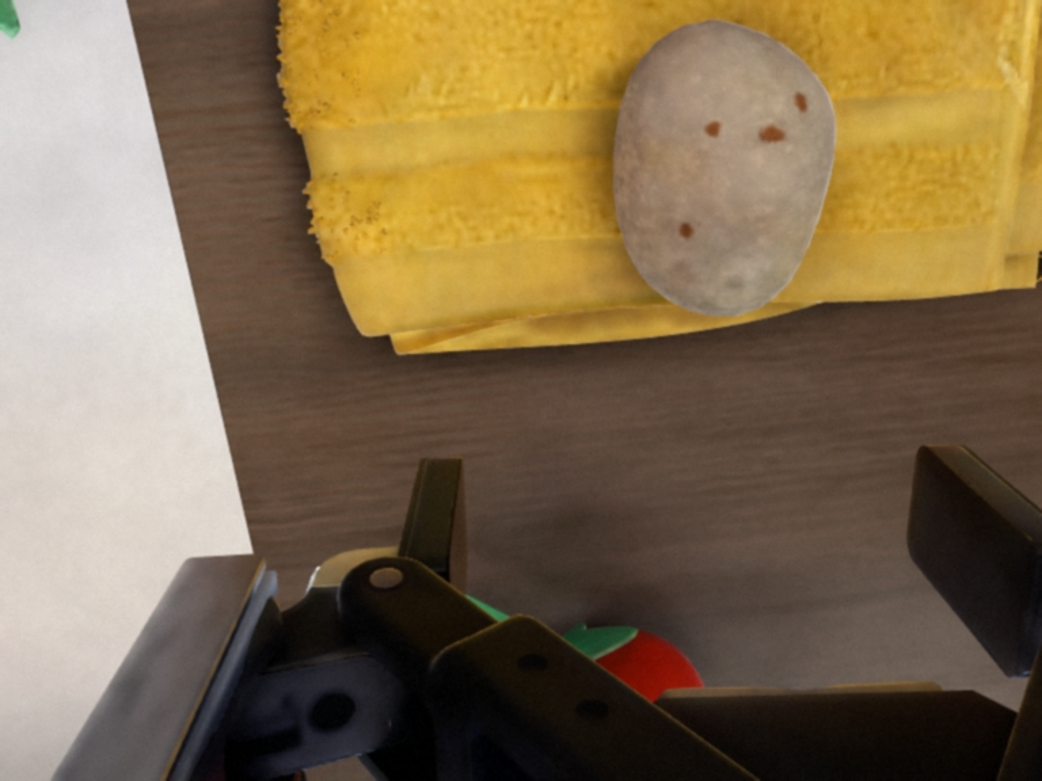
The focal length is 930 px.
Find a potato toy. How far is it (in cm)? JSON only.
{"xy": [745, 202], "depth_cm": 16.5}
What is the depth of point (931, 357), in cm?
24.0
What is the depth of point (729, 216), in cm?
16.6
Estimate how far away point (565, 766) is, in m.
0.080
